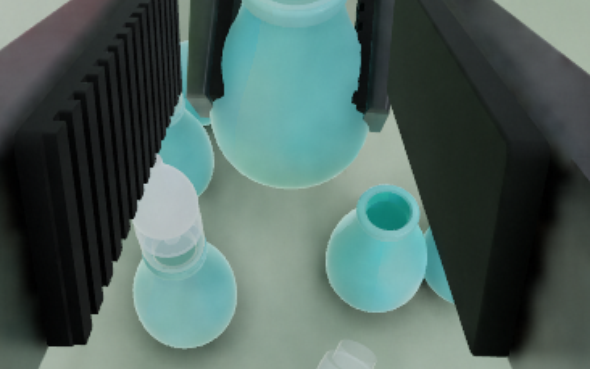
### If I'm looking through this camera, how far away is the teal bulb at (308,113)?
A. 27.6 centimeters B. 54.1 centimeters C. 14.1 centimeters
C.

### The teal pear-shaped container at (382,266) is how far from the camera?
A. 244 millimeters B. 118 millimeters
A.

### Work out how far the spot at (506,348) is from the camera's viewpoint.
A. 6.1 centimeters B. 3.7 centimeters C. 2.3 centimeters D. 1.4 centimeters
A.

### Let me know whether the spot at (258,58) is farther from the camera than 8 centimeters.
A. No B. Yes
B.

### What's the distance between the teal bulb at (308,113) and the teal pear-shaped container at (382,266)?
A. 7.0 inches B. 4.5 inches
B.

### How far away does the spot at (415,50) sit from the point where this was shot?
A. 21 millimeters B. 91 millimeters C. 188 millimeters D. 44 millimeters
B.

